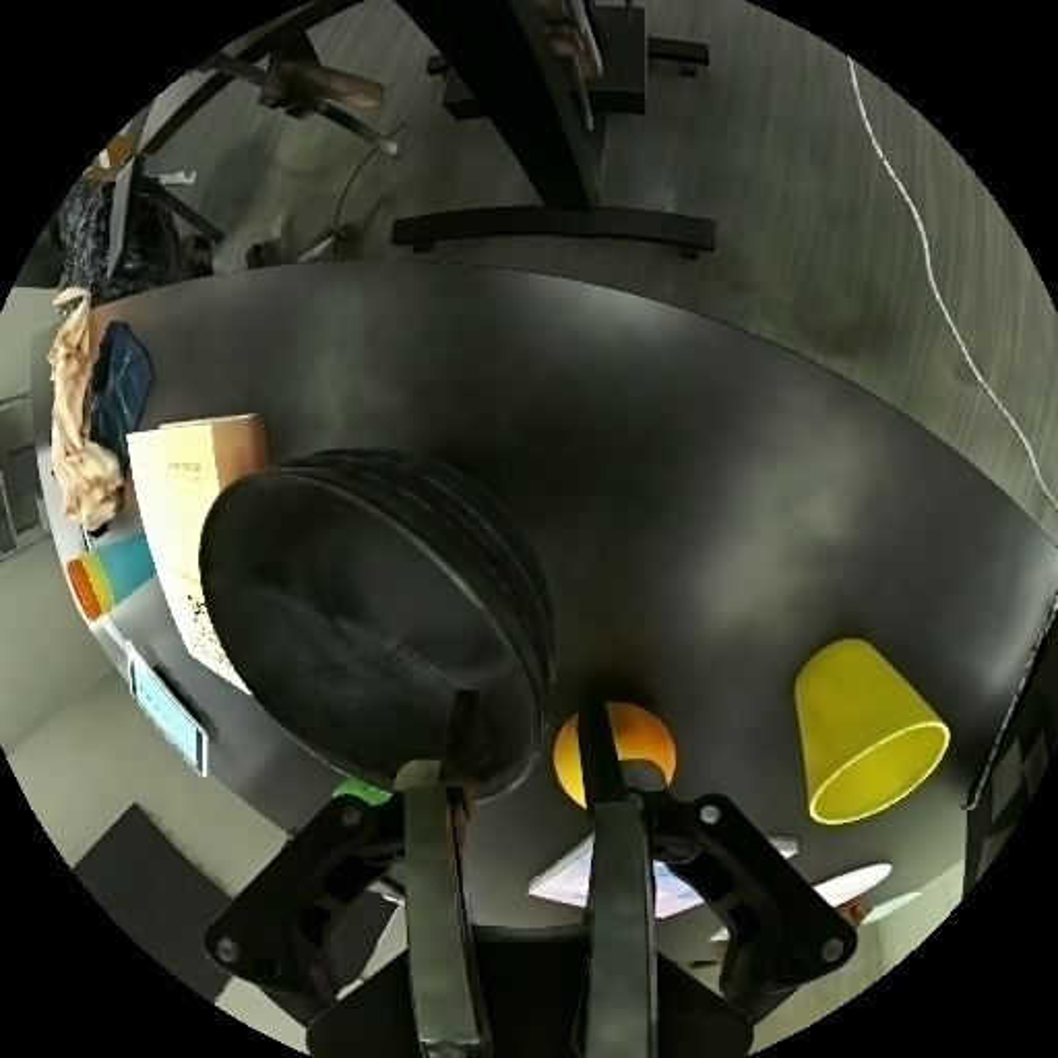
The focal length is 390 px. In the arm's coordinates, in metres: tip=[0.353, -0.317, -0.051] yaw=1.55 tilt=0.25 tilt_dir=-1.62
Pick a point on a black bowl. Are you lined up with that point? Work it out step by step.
Black bowl: pixel (304, 565)
Spot straight below the gripper: (536, 692)
Offset right in the picture ≈ -0.132 m
Offset up in the picture ≈ 0.016 m
Picture right, in the arm's axes = (cos(yaw), sin(yaw)) = (cos(1.55), sin(1.55)) = (0.021, 1.000)
Picture up, in the arm's axes = (-sin(yaw), cos(yaw)) = (-1.000, 0.021)
Move = offset right × picture right + offset up × picture up = -0.132 × (0.021, 1.000) + 0.016 × (-1.000, 0.021) = (-0.019, -0.132) m
Goal = tip + move = (0.353, -0.317) + (-0.019, -0.132) = (0.334, -0.449) m
Distance to move = √((-0.019)² + (-0.132)²) = 0.133 m
Lined up (within 0.02 m)? 0.133 ≥ 0.02, so no
